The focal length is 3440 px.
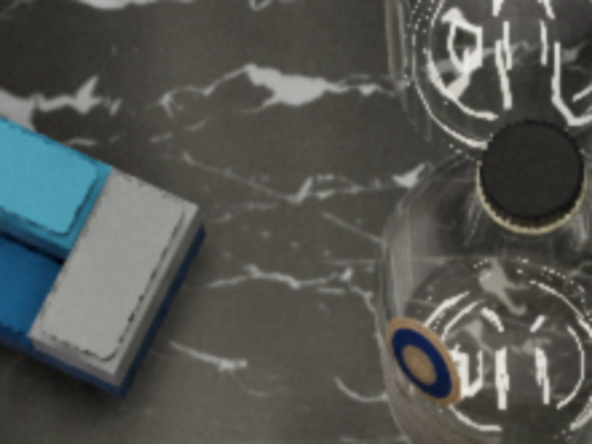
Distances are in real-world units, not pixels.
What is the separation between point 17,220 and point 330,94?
0.123 m

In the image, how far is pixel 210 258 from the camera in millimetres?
1184

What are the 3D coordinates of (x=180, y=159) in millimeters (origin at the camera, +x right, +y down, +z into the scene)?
(-40, -22, 1194)

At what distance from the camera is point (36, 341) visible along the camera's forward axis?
3.749ft

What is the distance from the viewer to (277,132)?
1.195 meters

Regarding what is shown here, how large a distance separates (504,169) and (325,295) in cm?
26.3

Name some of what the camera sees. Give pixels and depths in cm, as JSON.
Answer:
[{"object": "clear bottle", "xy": [558, 375], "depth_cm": 101.2}]

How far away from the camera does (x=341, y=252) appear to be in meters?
1.183

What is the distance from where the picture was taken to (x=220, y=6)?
120.8 centimetres

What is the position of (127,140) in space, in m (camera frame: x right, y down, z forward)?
(-0.058, -0.028, 1.197)

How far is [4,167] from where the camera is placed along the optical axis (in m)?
1.151

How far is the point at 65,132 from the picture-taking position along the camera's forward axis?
1.198 m

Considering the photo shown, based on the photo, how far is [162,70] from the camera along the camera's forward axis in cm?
120.3

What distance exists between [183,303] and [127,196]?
0.174ft
